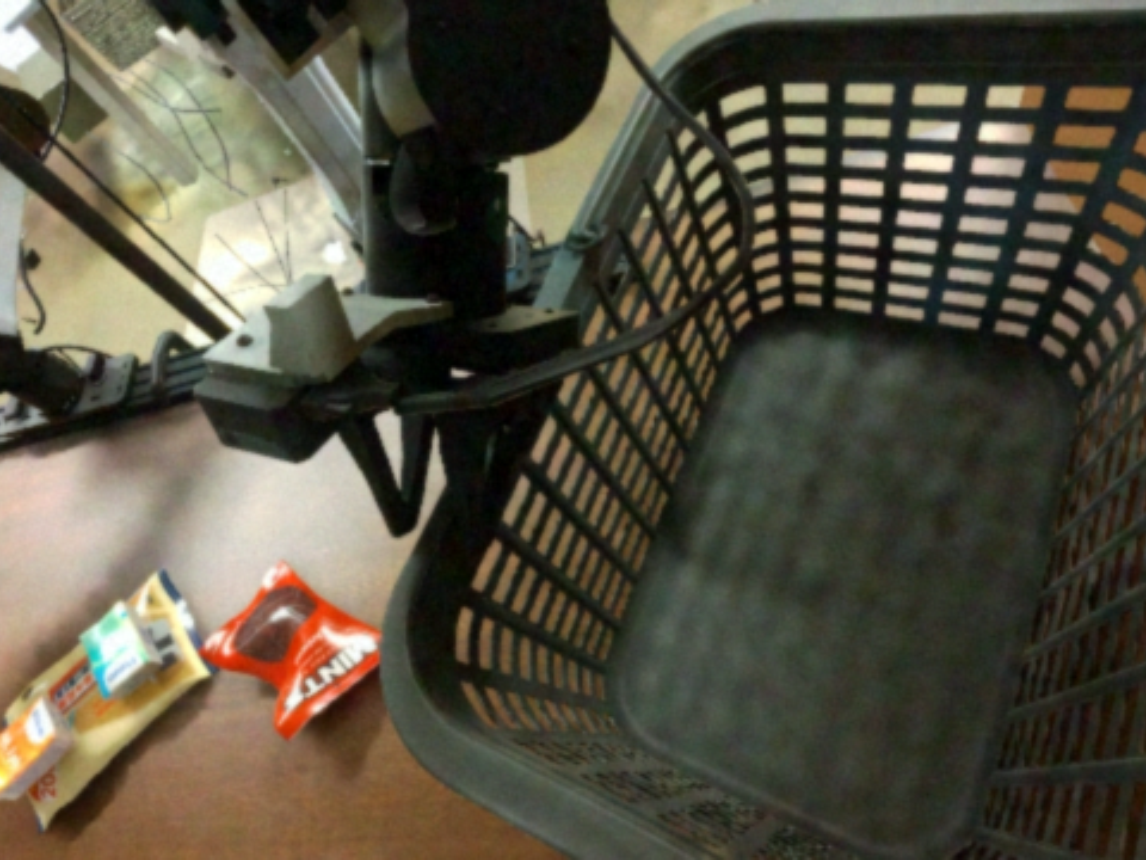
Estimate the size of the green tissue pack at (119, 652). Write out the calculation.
Real span: about 7.3 cm
Edge pixels: (102, 618), (137, 687)
Span in pixels = sqrt((137 - 102)^2 + (687 - 618)^2) = 77 px
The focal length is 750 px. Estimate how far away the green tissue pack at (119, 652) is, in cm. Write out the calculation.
Distance from the camera = focal length * real span / span in pixels = 750 * 7.3 / 77 = 71.1 cm
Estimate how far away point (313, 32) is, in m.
0.245
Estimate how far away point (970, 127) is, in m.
0.408
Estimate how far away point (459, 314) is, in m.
0.278
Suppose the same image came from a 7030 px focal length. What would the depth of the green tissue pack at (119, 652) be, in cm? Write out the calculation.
Distance from the camera = focal length * real span / span in pixels = 7030 * 7.3 / 77 = 666.5 cm
